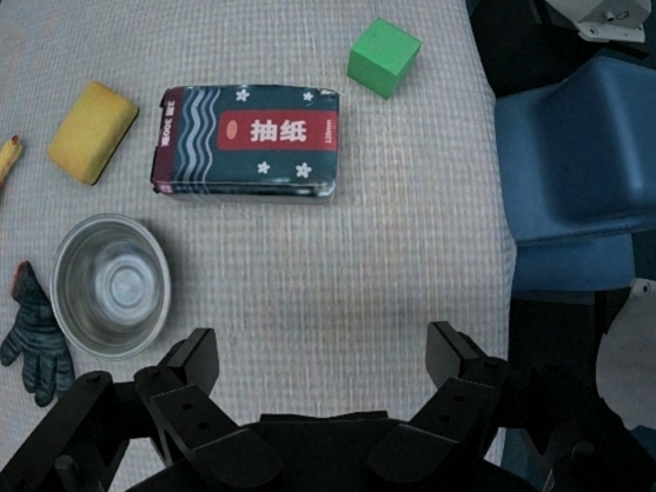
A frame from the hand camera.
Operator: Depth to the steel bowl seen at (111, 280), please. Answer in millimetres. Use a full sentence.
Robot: The photo places the steel bowl seen at (111, 280) at a depth of 334 millimeters.
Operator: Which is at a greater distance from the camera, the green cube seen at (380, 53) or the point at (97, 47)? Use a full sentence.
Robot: Given the green cube seen at (380, 53) and the point at (97, 47), the farther one from the lens is the point at (97, 47).
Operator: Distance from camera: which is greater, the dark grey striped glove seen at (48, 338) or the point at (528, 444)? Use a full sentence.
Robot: Of the dark grey striped glove seen at (48, 338) and the point at (528, 444), the camera is farther from the dark grey striped glove seen at (48, 338).
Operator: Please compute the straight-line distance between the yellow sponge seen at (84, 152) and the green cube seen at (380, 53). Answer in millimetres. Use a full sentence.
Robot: The segment joining the yellow sponge seen at (84, 152) and the green cube seen at (380, 53) has a length of 304 millimeters.
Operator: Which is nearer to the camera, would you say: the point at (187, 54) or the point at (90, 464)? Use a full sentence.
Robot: Between the point at (90, 464) and the point at (187, 54), the nearer to the camera turns out to be the point at (90, 464).
